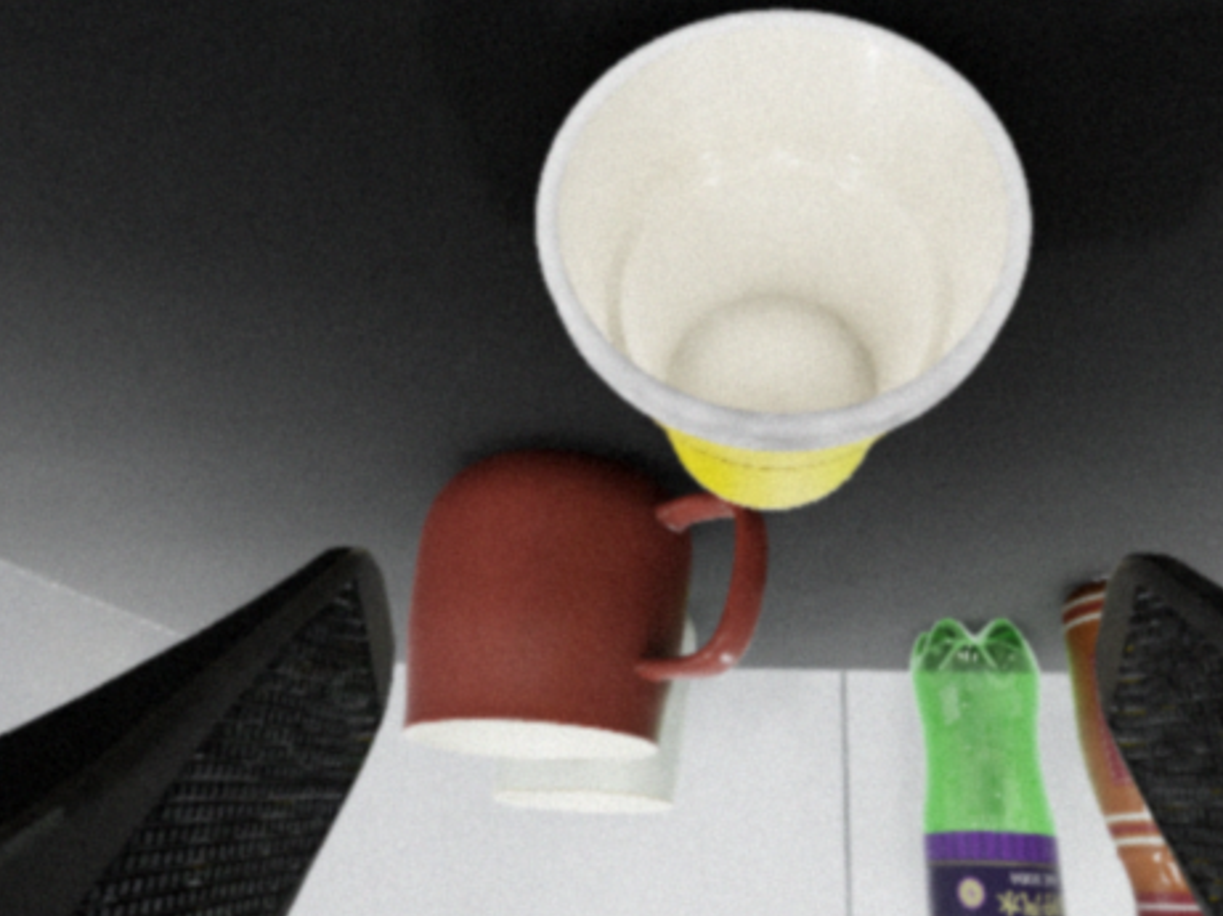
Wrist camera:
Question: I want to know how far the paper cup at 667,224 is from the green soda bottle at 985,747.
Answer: My estimate is 333 millimetres.

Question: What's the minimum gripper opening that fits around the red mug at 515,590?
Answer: Roughly 106 millimetres.

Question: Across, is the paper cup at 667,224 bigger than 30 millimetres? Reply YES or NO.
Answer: YES

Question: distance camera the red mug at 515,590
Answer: Depth: 262 millimetres.

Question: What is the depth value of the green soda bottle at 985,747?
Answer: It's 416 millimetres away.

